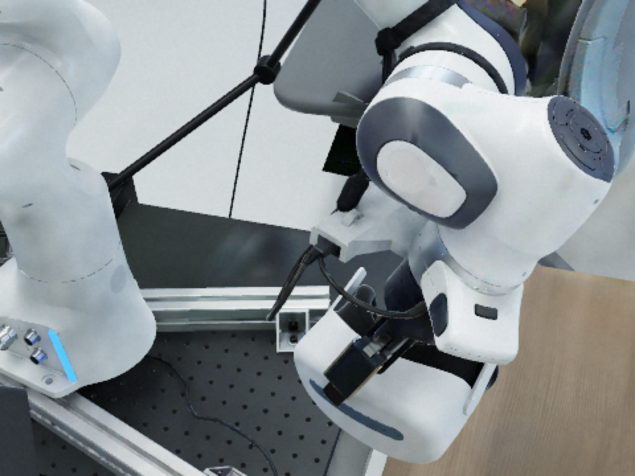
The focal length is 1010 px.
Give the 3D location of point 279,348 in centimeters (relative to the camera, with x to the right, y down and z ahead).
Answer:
(-4.5, 13.3, 121.5)

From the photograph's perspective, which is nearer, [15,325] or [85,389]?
[15,325]

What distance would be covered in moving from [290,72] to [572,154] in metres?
1.36

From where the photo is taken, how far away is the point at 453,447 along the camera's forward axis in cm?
111.8

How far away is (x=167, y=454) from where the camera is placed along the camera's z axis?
3.495 ft

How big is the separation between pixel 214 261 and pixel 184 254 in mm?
46

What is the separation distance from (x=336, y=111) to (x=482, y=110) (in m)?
1.24

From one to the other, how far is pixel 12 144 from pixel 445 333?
404 millimetres

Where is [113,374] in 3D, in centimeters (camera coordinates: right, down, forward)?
(-22.7, 15.2, 112.4)

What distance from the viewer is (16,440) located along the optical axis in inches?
25.94

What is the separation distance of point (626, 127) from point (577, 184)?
3.991 ft

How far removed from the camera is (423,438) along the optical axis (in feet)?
2.93

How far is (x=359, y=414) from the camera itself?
925 millimetres

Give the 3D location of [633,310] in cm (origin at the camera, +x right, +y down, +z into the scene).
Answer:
(39.3, 9.0, 125.6)

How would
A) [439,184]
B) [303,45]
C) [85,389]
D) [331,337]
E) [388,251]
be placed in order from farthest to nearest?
[303,45], [388,251], [85,389], [331,337], [439,184]

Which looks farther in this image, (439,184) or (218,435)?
(218,435)

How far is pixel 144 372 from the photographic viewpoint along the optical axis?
1206 millimetres

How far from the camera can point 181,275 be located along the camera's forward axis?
53.02 inches

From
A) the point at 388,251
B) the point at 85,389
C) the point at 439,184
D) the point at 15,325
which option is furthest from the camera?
the point at 388,251

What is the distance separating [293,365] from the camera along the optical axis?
120.0cm

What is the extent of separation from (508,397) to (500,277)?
1.442 ft

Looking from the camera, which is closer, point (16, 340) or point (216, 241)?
point (16, 340)

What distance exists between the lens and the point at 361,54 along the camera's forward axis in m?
2.03
